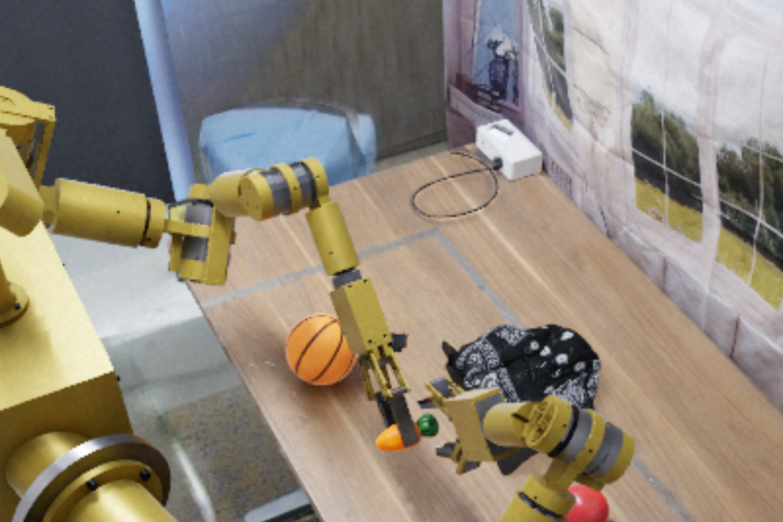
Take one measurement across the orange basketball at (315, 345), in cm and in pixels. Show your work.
Actual span ≈ 11.3 cm
Edges: (303, 318), (333, 382)
Apparent span = sqrt((333 - 303)^2 + (382 - 318)^2) = 71 px
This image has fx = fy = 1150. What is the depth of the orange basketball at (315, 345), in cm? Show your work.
Distance from the camera = focal length * actual span / apparent span = 1150 * 11.3 / 71 = 183.0 cm
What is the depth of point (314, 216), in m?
1.560
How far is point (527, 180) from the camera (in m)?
2.267
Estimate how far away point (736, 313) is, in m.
1.871
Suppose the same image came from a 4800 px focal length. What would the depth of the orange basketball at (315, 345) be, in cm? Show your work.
Distance from the camera = focal length * actual span / apparent span = 4800 * 11.3 / 71 = 763.9 cm
